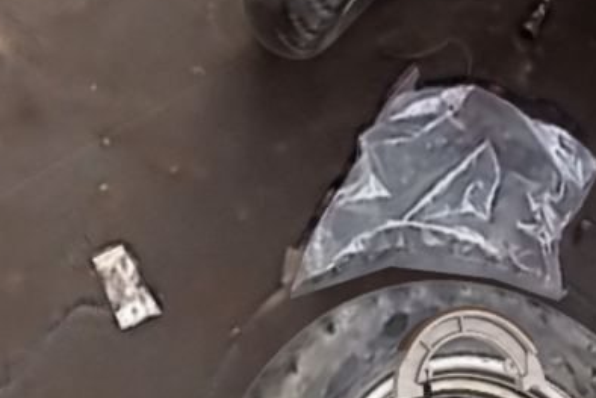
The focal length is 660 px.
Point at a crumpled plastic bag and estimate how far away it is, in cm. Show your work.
Position in the image: (475, 162)
Edge pixels: (344, 179), (558, 241)
Apparent size = sqrt((558 - 344)**2 + (241 - 179)**2) = 223 px
Real size ~ 22.4 cm
Depth = focal length * real size / apparent size = 660 * 22.4 / 223 = 66.3 cm
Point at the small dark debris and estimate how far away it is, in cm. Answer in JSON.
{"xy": [531, 26], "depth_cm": 84.8}
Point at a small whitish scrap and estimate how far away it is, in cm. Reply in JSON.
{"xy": [139, 303], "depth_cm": 60.2}
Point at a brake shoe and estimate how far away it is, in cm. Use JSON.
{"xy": [421, 342], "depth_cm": 50.9}
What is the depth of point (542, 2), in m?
0.879
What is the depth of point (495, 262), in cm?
65.4
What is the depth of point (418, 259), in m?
0.646
